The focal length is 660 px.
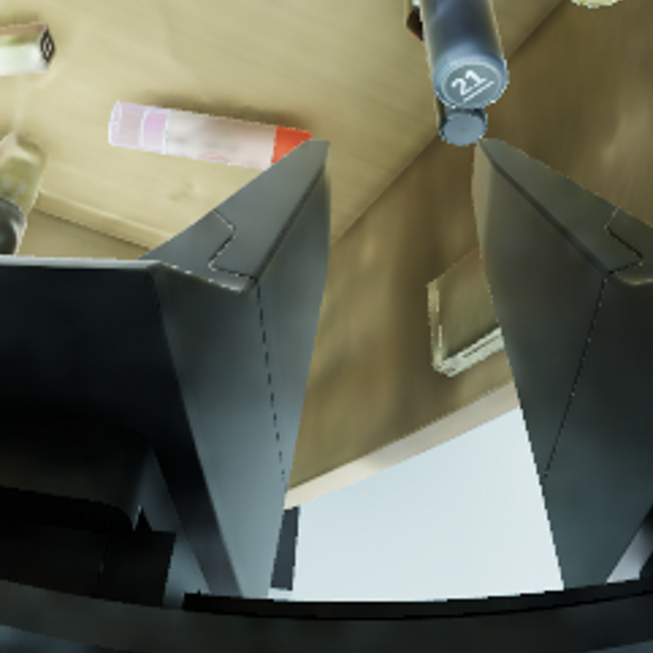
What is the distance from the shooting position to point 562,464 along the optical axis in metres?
0.077

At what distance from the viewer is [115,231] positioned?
0.296 meters

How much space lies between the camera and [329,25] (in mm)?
192

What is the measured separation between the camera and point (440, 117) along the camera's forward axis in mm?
140

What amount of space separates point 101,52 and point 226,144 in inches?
2.17

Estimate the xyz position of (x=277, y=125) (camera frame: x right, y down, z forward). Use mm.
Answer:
(-18, -73, 233)

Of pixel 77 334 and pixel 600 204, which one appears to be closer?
pixel 77 334

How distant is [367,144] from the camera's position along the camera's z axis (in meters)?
0.240

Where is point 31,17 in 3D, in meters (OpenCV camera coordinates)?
(-0.102, -0.099, 0.188)

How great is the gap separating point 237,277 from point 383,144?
191 millimetres

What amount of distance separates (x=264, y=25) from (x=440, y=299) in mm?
103

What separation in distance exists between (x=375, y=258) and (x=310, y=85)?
0.245 feet

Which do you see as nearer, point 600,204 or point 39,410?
point 39,410

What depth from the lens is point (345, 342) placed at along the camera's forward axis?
0.867 ft

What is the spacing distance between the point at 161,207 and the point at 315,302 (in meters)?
0.201

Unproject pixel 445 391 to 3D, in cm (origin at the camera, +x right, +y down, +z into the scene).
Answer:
(3.6, 2.0, 19.6)

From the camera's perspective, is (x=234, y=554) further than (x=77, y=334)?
Yes

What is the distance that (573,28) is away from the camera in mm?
171

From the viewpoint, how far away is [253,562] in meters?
0.072

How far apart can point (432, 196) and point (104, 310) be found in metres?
0.200

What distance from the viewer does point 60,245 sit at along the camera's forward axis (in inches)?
11.14
